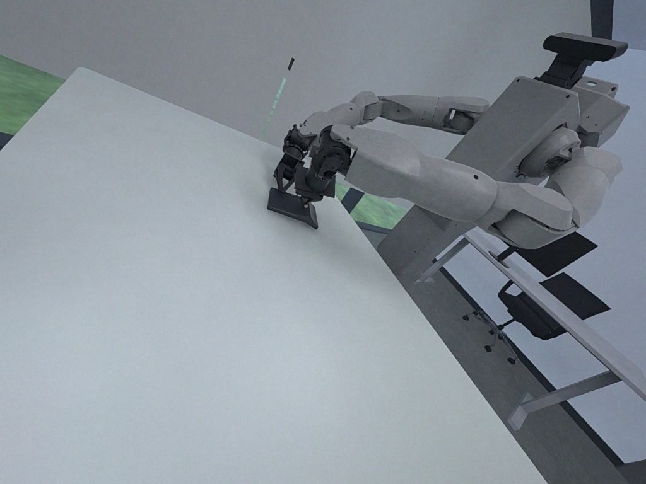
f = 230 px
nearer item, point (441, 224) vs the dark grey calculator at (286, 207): the dark grey calculator at (286, 207)
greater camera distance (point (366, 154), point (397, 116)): point (397, 116)
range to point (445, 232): 0.890 m
